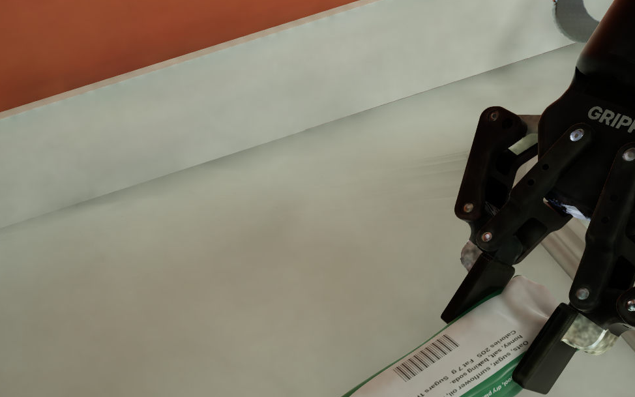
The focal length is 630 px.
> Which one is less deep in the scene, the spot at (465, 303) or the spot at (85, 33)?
spot at (465, 303)
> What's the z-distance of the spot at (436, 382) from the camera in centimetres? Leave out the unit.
25.7
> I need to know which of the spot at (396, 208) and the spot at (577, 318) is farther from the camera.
spot at (396, 208)
